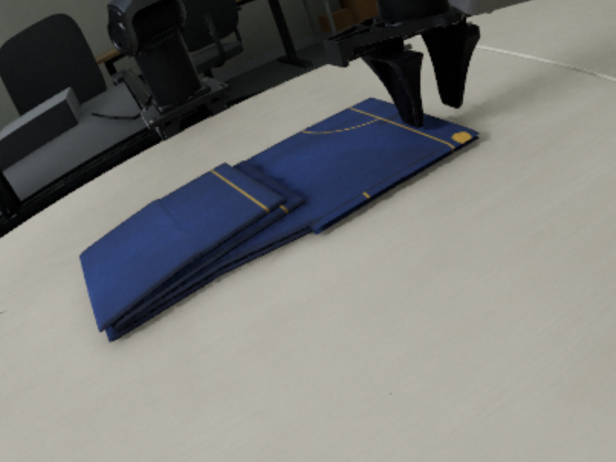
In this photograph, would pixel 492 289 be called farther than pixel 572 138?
No

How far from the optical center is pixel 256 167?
15.68 inches

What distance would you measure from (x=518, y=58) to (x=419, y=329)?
0.412 metres

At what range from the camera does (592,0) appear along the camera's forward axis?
25.11 inches

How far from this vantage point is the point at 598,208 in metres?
0.242

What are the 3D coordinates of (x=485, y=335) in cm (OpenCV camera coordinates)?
(8.6, 5.0, 20.1)

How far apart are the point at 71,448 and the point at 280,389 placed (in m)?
0.132

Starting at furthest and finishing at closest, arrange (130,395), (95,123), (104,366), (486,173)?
1. (95,123)
2. (486,173)
3. (104,366)
4. (130,395)

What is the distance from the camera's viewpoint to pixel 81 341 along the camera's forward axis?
11.36 inches

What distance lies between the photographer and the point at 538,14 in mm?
611

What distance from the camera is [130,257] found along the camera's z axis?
1.054 feet

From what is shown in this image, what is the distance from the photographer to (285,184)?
0.356 m

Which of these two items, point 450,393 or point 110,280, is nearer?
point 450,393

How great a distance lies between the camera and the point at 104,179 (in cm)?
54.2

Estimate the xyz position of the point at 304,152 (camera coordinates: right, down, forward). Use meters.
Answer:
(-0.003, -0.069, 0.392)

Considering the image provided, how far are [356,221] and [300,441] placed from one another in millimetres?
160

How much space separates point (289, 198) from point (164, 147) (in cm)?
30.0
